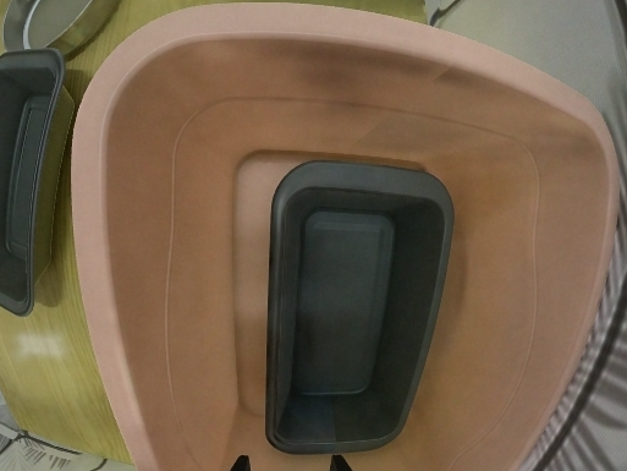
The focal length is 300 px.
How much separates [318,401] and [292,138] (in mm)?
245

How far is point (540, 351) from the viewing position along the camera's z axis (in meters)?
0.13

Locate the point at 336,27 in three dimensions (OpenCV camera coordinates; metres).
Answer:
(0.008, -0.058, 0.070)

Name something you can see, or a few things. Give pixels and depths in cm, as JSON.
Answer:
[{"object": "dark grey loaf pan", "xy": [362, 340], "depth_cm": 27.2}]

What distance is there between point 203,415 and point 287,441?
0.11 m

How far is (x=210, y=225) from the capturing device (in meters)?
0.18

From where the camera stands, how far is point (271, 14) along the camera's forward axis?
0.07 m

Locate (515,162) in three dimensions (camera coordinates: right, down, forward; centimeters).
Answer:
(12.4, -4.6, 15.1)

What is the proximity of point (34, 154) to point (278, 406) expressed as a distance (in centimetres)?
35.0

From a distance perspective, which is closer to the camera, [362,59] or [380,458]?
[362,59]

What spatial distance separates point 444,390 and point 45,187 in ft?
1.31

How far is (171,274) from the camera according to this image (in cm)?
12.1

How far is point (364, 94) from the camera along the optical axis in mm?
111

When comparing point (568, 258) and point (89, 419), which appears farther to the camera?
point (89, 419)

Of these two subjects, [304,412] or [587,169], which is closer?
[587,169]

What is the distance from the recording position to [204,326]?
0.17m

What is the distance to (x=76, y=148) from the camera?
66 mm

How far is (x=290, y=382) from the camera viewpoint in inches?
10.39
